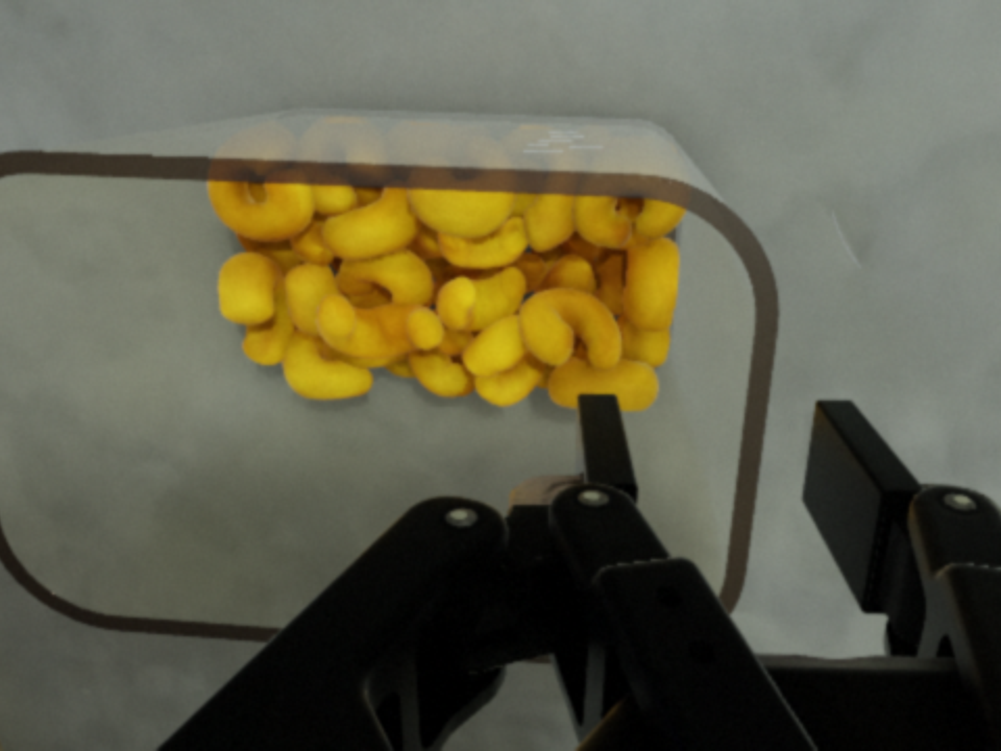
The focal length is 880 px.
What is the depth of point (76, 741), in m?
0.416
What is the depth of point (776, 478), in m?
0.334
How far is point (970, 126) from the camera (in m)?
0.282
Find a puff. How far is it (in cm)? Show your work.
Position in the image: (351, 234)
Edges: (360, 208), (383, 254)
Size in pixels = √((383 - 360)² + (254 - 208)²) = 51 px
True size ≈ 1.5 cm
Depth = focal length × true size / size in pixels = 880 × 1.5 / 51 = 25.9 cm
